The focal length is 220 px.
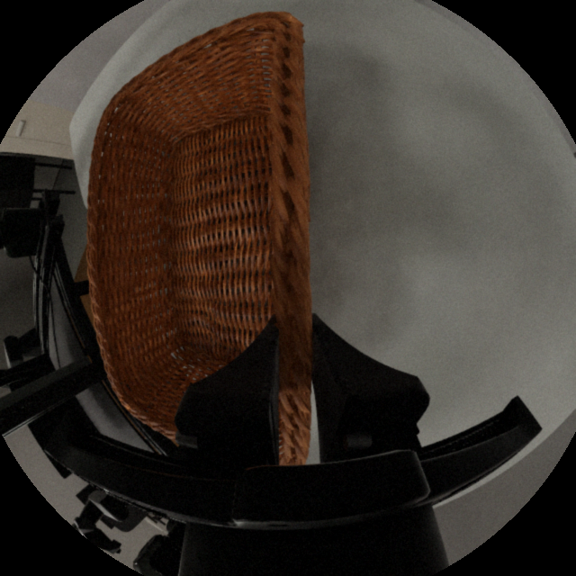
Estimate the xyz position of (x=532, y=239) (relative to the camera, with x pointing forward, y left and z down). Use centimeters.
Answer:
(11.2, -22.8, -4.5)

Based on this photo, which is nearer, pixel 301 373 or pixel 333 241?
pixel 301 373

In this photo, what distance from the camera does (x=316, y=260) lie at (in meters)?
0.173

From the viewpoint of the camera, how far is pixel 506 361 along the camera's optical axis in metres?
0.137

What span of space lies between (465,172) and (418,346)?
0.156 m

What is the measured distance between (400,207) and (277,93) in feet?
0.406

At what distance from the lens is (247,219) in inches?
6.36

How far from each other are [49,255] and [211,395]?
0.526 m

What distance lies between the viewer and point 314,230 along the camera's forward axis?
16.9 centimetres

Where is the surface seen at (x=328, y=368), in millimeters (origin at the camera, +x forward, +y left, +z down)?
(62, -12, 24)

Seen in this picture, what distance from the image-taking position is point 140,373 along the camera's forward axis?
0.566ft

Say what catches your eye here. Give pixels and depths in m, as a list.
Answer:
- brown wicker basket (294, 364): 0.089 m

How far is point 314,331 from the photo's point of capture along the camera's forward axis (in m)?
0.086

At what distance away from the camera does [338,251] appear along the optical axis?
0.548 feet

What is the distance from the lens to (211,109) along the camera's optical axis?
0.136 m

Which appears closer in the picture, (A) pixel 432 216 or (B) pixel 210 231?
(A) pixel 432 216

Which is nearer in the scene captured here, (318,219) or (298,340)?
(298,340)

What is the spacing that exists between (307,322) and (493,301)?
0.597 feet
